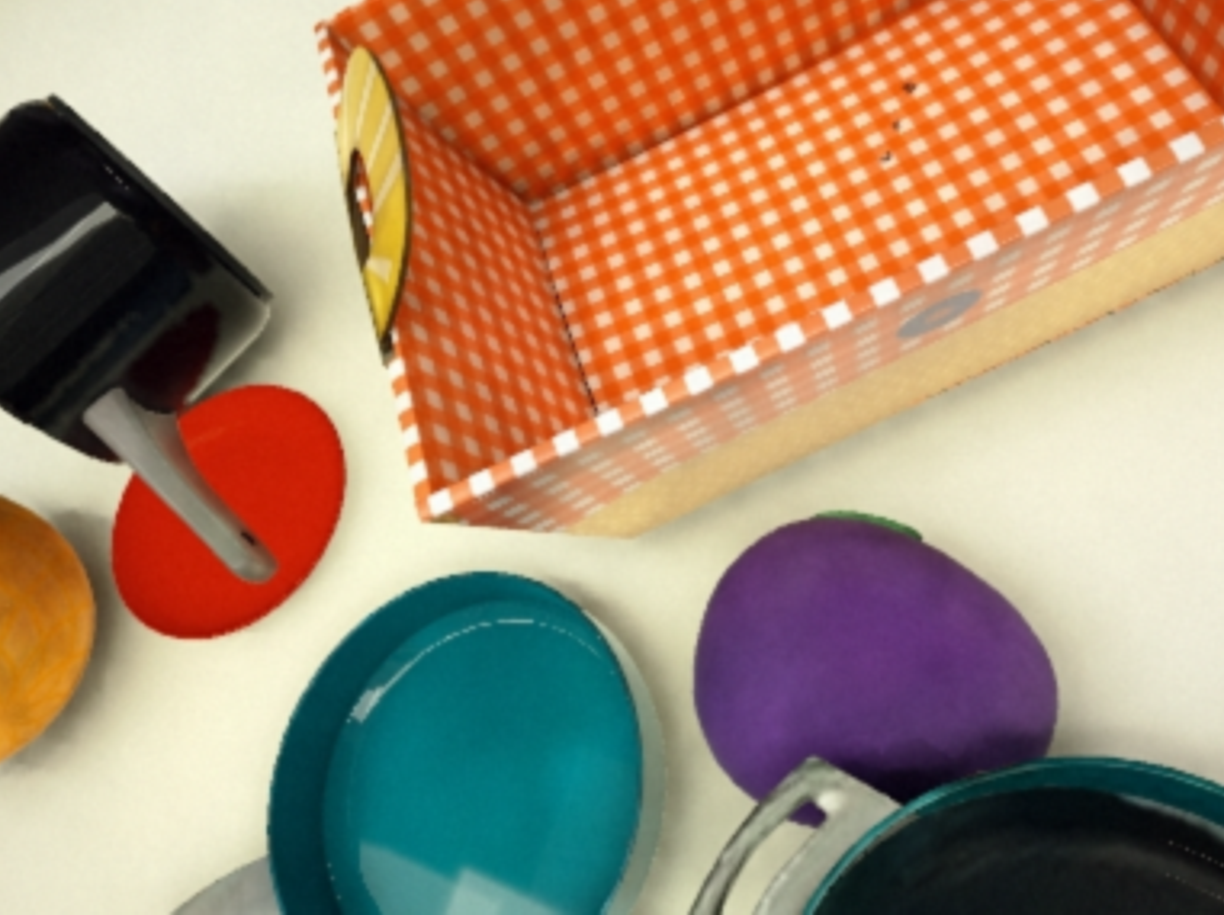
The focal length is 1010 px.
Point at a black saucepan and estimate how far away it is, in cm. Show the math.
Position in the image: (11, 248)
Edges: (29, 426), (207, 231)
Apparent size = sqrt((207 - 29)**2 + (426 - 231)**2) = 264 px
Actual size ~ 8.3 cm
Distance = focal length * actual size / apparent size = 1010 * 8.3 / 264 = 31.8 cm
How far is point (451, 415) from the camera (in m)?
0.247
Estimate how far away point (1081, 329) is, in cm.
29.3
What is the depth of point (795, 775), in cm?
19.1
